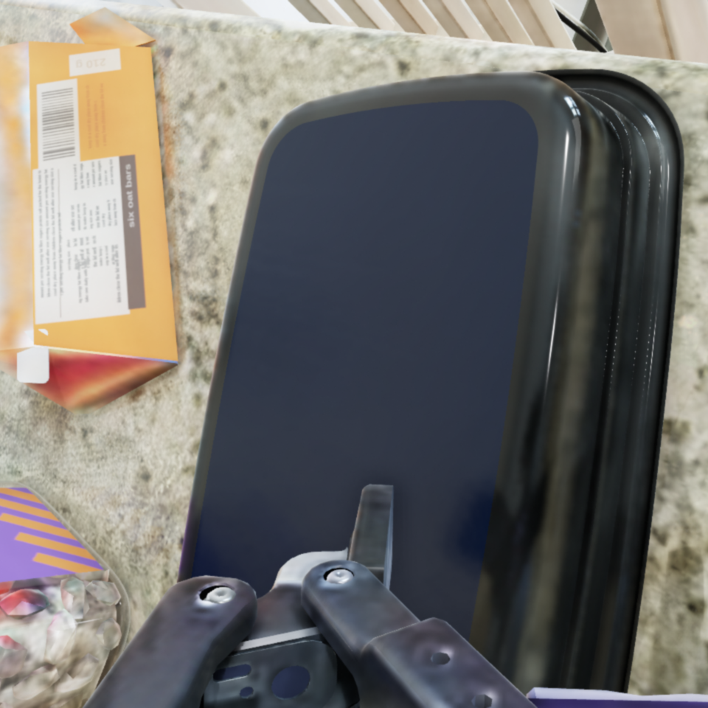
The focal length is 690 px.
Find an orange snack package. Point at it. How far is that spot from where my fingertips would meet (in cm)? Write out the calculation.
Where the fingertips would meet: at (551, 516), depth ≈ 16.9 cm
Orange snack package: at (54, 240), depth ≈ 30.1 cm
Forward = object depth - fingertip depth = 30.1 - 16.9 = 13.2 cm
Right of the fingertips ≈ -19.5 cm
Down from the fingertips ≈ -8.9 cm
Straight-line distance = √(forward² + right² + down²) = √(13.2² + (-19.5)² + (-8.9)²) = 25.2 cm
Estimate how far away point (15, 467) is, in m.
0.349
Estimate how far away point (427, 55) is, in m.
0.255
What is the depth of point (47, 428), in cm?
34.0
